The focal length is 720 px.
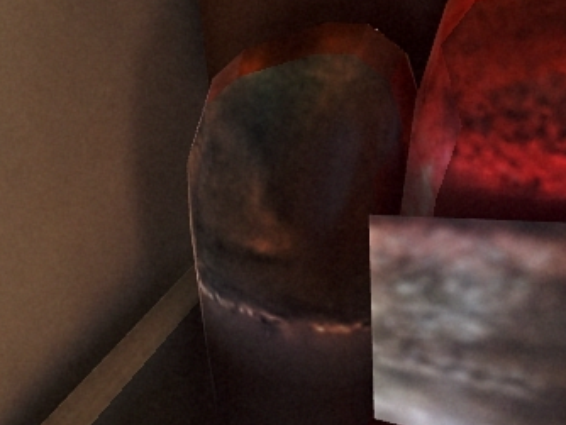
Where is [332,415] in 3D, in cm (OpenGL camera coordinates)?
(1.0, -4.0, -14.4)

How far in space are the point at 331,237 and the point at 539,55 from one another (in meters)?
0.046

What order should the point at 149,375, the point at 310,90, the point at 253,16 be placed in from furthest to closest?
the point at 253,16 > the point at 149,375 > the point at 310,90

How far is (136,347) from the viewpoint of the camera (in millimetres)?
151

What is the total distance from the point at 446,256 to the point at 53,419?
0.260ft

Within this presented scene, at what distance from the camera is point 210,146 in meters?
0.132

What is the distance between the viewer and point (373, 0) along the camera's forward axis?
0.533ft

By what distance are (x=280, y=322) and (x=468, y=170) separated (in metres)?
0.051

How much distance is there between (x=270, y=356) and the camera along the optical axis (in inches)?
5.68

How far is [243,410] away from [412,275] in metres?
0.066

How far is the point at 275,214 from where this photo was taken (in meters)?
0.128

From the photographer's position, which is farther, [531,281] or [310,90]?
[310,90]

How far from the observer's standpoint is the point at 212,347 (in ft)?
0.506

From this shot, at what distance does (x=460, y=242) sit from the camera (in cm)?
10.1

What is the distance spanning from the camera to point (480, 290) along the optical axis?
0.338ft

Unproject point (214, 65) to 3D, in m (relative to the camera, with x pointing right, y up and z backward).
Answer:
(-0.018, 0.038, -0.185)

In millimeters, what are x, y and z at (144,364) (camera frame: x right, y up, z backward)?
(-29, -31, -148)

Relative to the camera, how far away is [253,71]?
127 mm

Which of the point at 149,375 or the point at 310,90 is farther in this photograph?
the point at 149,375

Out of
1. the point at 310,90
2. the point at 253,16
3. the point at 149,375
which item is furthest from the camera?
the point at 253,16

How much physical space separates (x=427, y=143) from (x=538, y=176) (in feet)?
0.061
